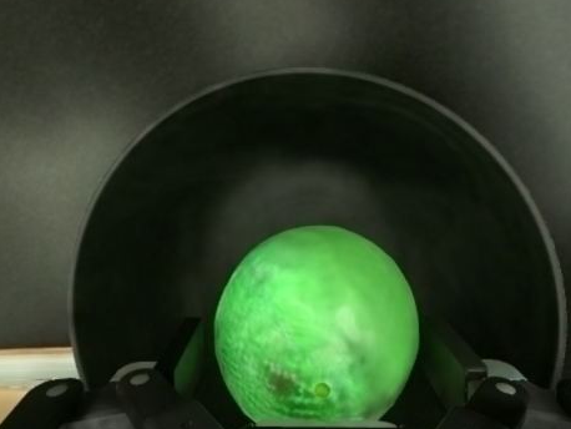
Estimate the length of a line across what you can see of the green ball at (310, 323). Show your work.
True size ≈ 7.2 cm
Edges: (214, 325), (418, 322)
Apparent size = √((418 − 214)² + (325 − 322)²) = 204 px
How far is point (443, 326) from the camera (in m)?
0.142
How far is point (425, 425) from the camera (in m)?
0.160
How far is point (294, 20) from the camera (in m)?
0.193
